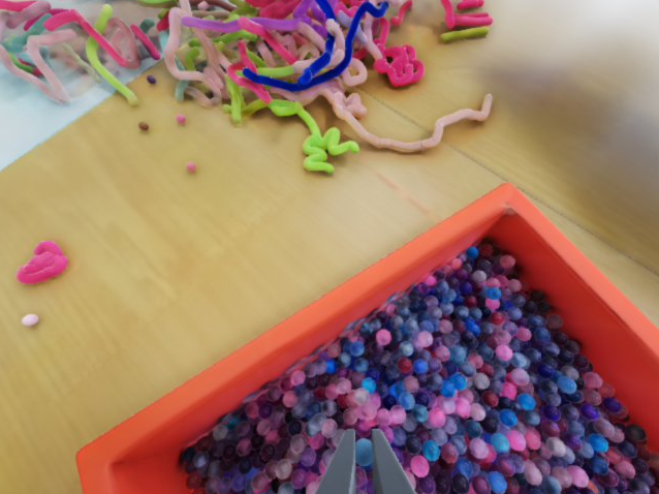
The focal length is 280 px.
Q1. How do I reposition the tool tip sideways and up or down so it's aimed at the long pale pink strand seen at (337, 100)?
A: 1 inch left and 6 inches up
B: 1 inch left and 6 inches down
A1. A

Q2. How do I reposition the tool tip sideways and up or down so it's aimed at the pink coiled strand seen at (45, 258)?
A: 9 inches right and 2 inches up
B: 9 inches right and 2 inches down
C: 9 inches left and 2 inches up
D: 9 inches left and 2 inches down
A2. C

Q3. How do I reposition the tool tip sideways and up or down so it's aimed at the pink looped strand seen at (405, 63)?
A: 2 inches left and 8 inches down
B: 2 inches left and 8 inches up
C: 2 inches right and 8 inches up
D: 2 inches right and 8 inches down
A3. C

